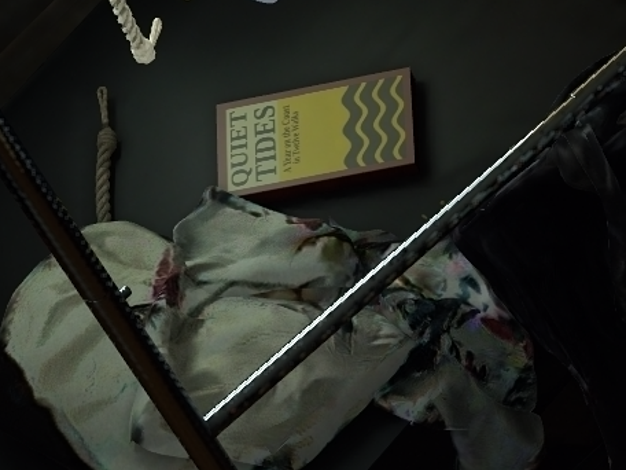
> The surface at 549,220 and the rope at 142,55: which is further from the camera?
the surface at 549,220
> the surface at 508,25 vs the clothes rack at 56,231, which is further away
the surface at 508,25
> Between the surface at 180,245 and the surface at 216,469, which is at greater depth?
the surface at 180,245
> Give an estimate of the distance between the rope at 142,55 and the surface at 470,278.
0.78 meters
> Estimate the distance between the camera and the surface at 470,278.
3.33 meters
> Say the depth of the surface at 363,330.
3.32 meters
